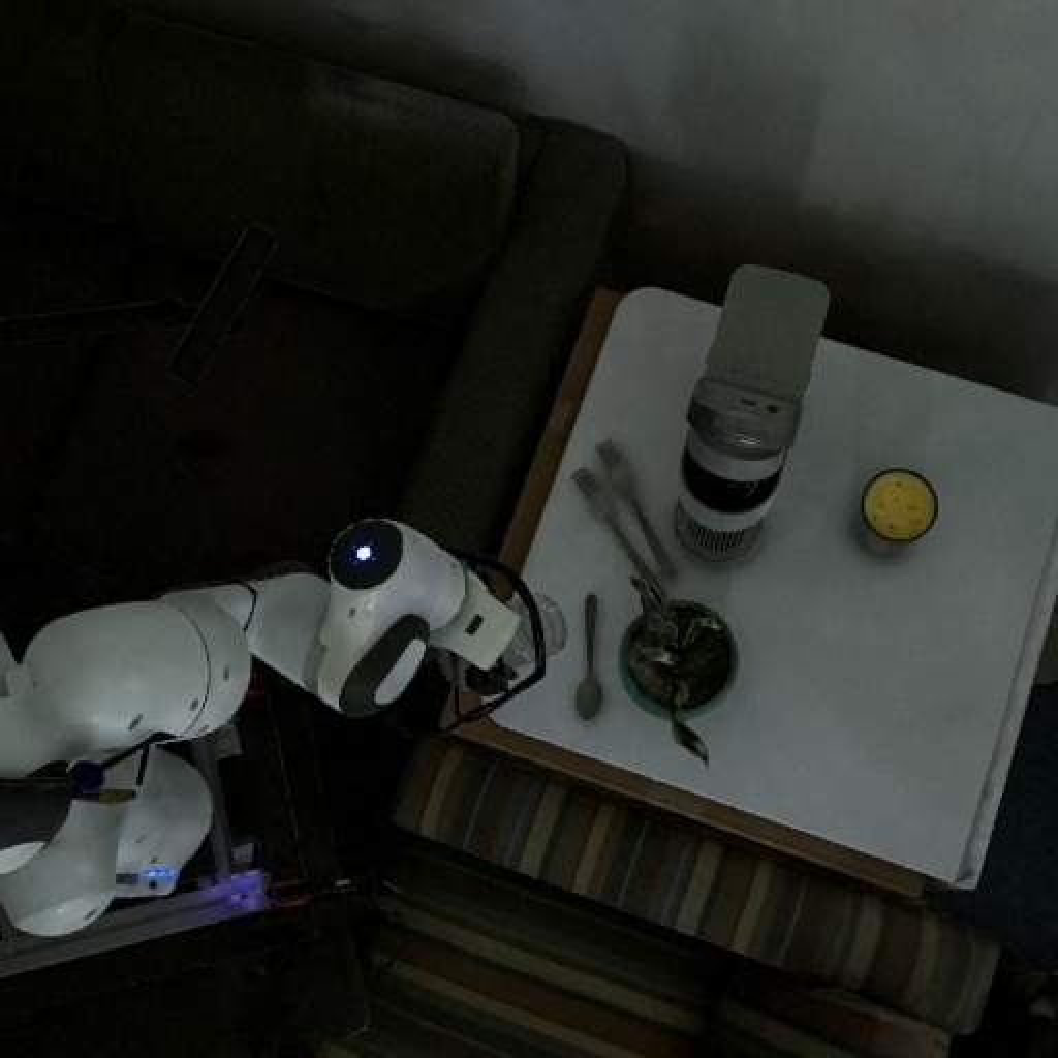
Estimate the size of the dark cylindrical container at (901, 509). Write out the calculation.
Real size ≈ 11.7 cm
Edge pixels: (859, 545), (925, 479)
Size in the image = √((925 − 859)² + (545 − 479)²) = 93 px
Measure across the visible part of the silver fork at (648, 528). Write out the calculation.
Real size ≈ 19.6 cm
Edge pixels: (603, 443), (675, 578)
Size in the image = √((675 − 603)² + (578 − 443)²) = 153 px
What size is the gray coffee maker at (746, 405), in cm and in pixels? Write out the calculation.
Real size ≈ 29.0 cm
Edge pixels: (715, 530), (780, 270)
Size in the image = √((780 − 715)² + (530 − 270)²) = 268 px
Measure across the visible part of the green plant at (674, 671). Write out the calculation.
Real size ≈ 13.6 cm
Edge pixels: (618, 653), (731, 691)
Size in the image = √((731 − 618)² + (691 − 653)²) = 119 px
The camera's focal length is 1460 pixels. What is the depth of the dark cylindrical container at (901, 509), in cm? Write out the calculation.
Distance = focal length × real size / size in the image = 1460 × 11.7 / 93 = 183.7 cm
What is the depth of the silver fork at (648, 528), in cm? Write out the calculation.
Distance = focal length × real size / size in the image = 1460 × 19.6 / 153 = 187.0 cm
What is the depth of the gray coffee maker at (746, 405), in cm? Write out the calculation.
Distance = focal length × real size / size in the image = 1460 × 29.0 / 268 = 158.0 cm
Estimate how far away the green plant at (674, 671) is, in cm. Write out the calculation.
Distance = focal length × real size / size in the image = 1460 × 13.6 / 119 = 166.9 cm
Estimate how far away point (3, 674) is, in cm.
104.3
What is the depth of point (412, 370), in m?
2.146
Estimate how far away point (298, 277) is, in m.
2.119
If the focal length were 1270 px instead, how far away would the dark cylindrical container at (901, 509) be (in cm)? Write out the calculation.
Distance = focal length × real size / size in the image = 1270 × 11.7 / 93 = 159.8 cm
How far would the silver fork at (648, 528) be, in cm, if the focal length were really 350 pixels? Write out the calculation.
Distance = focal length × real size / size in the image = 350 × 19.6 / 153 = 44.8 cm
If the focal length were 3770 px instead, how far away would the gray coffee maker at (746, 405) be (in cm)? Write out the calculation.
Distance = focal length × real size / size in the image = 3770 × 29.0 / 268 = 407.9 cm
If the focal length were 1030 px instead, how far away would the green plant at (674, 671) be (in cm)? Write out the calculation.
Distance = focal length × real size / size in the image = 1030 × 13.6 / 119 = 117.7 cm
